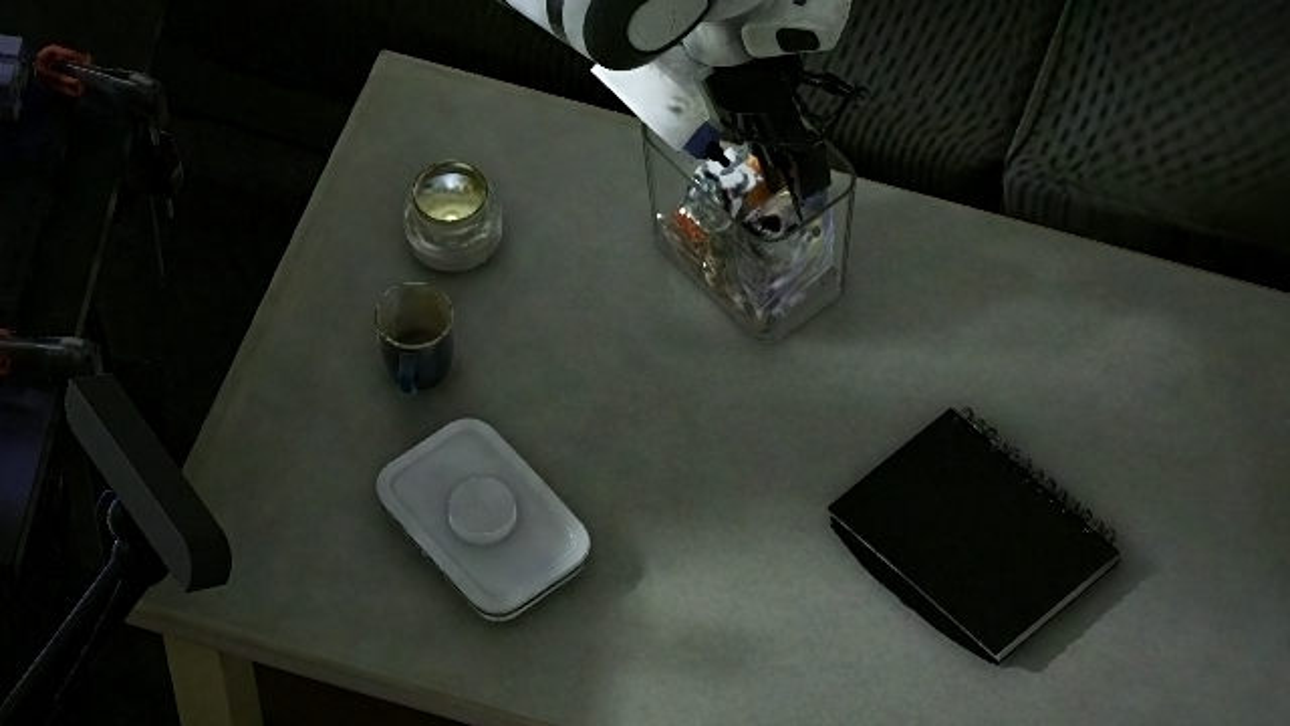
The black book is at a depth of 12.2 feet.
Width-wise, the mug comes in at 0.2 feet.
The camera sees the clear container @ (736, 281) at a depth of 12.4 feet.
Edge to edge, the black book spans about 0.6 feet.
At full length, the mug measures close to 0.3 feet.
